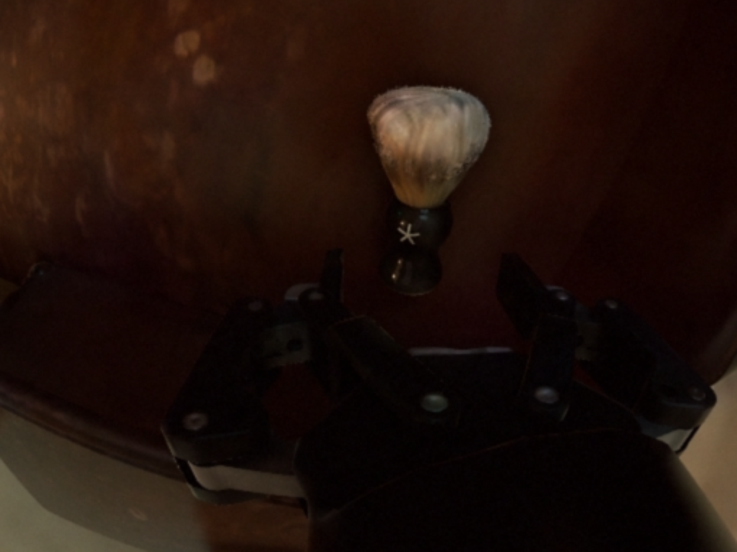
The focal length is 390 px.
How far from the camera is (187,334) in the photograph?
22.6 centimetres

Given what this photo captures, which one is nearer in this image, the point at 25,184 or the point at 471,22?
the point at 471,22

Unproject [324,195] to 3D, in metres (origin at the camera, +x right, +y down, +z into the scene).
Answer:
(-0.023, -0.043, 0.205)

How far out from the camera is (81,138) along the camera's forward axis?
0.175m

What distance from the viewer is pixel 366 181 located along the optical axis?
7.89 inches

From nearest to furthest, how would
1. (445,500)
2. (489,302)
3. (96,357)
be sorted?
(445,500)
(96,357)
(489,302)

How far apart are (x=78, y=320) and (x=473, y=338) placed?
10.43 inches

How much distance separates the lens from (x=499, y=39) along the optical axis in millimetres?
157

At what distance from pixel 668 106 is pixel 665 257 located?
8.6 cm

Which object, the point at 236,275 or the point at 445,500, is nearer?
the point at 445,500

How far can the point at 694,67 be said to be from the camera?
0.446 ft

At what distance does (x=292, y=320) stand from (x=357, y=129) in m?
0.109

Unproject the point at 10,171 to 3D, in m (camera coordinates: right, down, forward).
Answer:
(-0.242, -0.068, 0.180)

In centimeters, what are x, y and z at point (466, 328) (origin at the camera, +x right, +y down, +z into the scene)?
(6.7, 3.7, 26.3)

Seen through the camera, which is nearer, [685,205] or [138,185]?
[685,205]

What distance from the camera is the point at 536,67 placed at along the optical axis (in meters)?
0.164

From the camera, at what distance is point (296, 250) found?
0.224m

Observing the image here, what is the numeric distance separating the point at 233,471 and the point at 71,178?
21.7 cm

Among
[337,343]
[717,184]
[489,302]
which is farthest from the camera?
[489,302]

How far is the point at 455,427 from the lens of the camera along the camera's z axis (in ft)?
0.258

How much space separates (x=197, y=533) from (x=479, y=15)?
339 mm

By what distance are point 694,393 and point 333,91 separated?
186mm

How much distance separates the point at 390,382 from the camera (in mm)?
82
